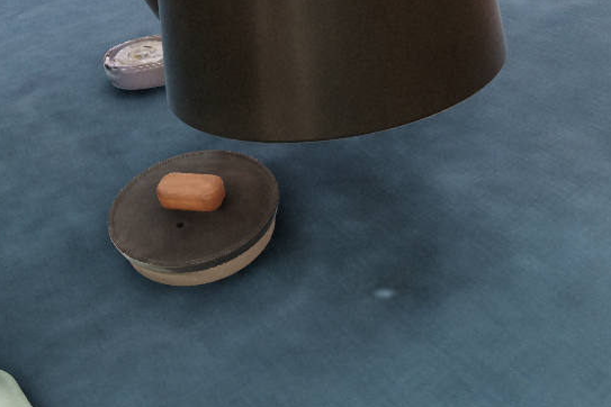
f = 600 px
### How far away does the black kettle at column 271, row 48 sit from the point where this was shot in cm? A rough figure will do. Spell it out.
thirteen centimetres

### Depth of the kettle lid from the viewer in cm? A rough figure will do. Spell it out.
twenty centimetres

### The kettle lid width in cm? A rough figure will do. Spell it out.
six centimetres

